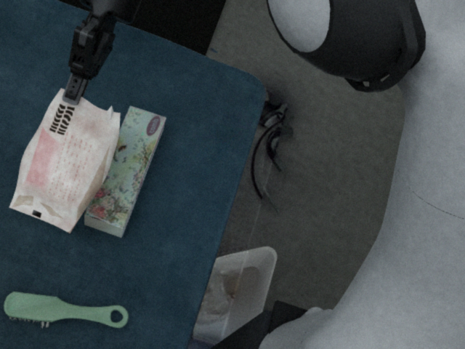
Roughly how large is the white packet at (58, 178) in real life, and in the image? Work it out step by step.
Physical size ≈ 16.8 cm
Edge pixels: (41, 220), (91, 103)
Apparent size = √((91 - 41)² + (220 - 103)²) = 127 px
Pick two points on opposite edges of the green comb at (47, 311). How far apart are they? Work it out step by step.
Physical size ≈ 16.6 cm
Edge pixels: (3, 306), (127, 322)
Apparent size = √((127 - 3)² + (322 - 306)²) = 125 px
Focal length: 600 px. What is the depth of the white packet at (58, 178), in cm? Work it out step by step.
Distance from the camera = focal length × physical size / apparent size = 600 × 16.8 / 127 = 79.4 cm
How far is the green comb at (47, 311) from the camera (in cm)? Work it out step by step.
Distance from the camera = focal length × physical size / apparent size = 600 × 16.6 / 125 = 79.7 cm
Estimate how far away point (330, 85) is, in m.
1.992
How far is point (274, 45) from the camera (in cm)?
202.1
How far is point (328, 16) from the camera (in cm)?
34.4
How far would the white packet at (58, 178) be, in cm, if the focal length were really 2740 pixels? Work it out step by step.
Distance from the camera = focal length × physical size / apparent size = 2740 × 16.8 / 127 = 362.5 cm
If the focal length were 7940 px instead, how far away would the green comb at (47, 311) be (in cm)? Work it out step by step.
Distance from the camera = focal length × physical size / apparent size = 7940 × 16.6 / 125 = 1054.4 cm
